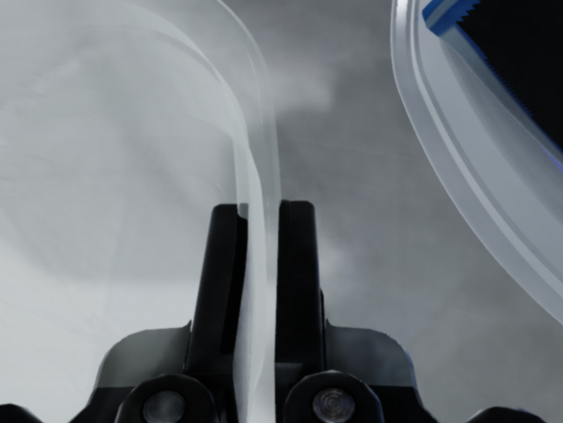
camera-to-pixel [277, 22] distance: 21 cm
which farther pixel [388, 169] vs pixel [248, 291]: pixel [388, 169]
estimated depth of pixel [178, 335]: 9 cm
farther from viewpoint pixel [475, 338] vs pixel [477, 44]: pixel [475, 338]
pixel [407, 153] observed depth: 21 cm
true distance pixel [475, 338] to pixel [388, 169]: 7 cm
